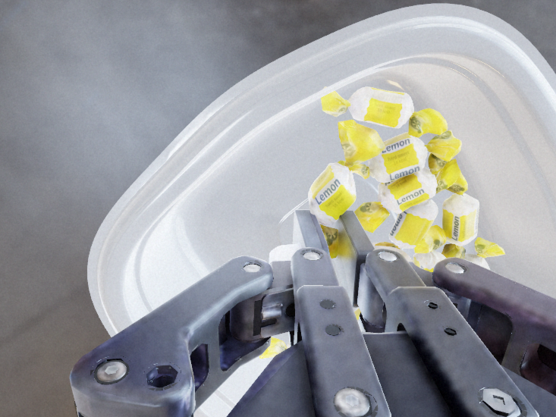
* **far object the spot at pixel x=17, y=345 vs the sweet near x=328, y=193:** The spot at pixel x=17, y=345.
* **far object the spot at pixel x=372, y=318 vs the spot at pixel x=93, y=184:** The spot at pixel x=93, y=184.
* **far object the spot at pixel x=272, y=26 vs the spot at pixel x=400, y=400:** The spot at pixel x=272, y=26.
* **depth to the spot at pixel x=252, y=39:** 0.165 m.
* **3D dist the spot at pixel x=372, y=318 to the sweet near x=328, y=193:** 0.048 m.
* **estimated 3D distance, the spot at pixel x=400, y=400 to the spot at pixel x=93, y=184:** 0.154 m.
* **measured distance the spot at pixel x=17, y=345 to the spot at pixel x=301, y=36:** 0.203 m.
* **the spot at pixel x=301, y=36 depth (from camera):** 0.166 m.
